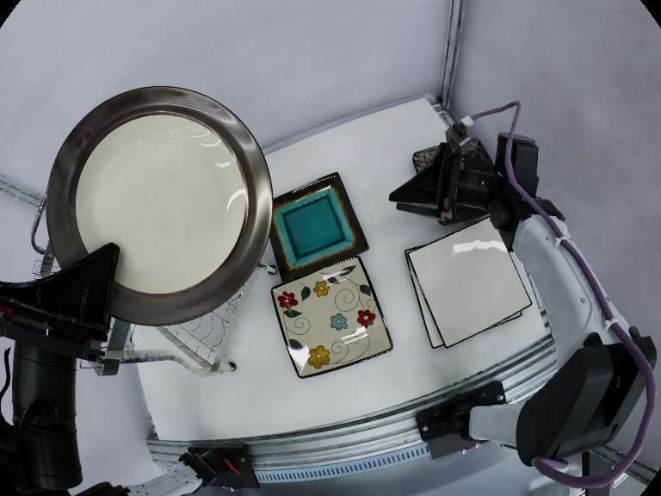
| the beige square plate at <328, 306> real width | 21.6 cm |
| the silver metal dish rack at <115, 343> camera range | 27.1 cm |
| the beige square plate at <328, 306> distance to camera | 56.8 cm |
